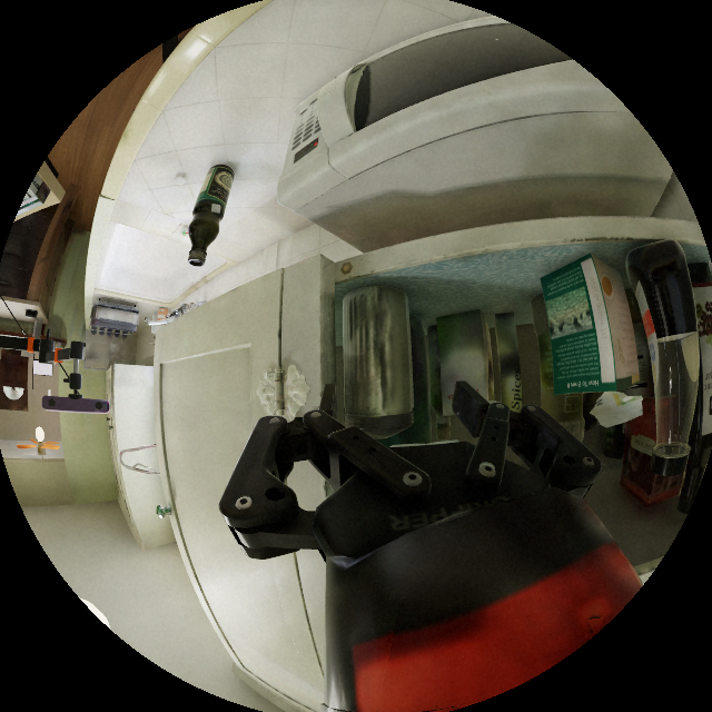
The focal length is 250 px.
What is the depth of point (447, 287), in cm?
23.5
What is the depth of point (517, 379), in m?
0.304
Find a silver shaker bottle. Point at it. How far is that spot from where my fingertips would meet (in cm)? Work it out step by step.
Where the fingertips would meet: pixel (394, 389), depth: about 16.9 cm
Silver shaker bottle: pixel (381, 310), depth: about 22.7 cm
Forward = object depth - fingertip depth = 22.7 - 16.9 = 5.8 cm
Right of the fingertips: about -0.3 cm
Down from the fingertips: about -6.3 cm
Distance = sqrt(forward^2 + right^2 + down^2) = sqrt(5.8^2 + (-0.3)^2 + (-6.3)^2) = 8.6 cm
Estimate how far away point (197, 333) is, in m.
0.306
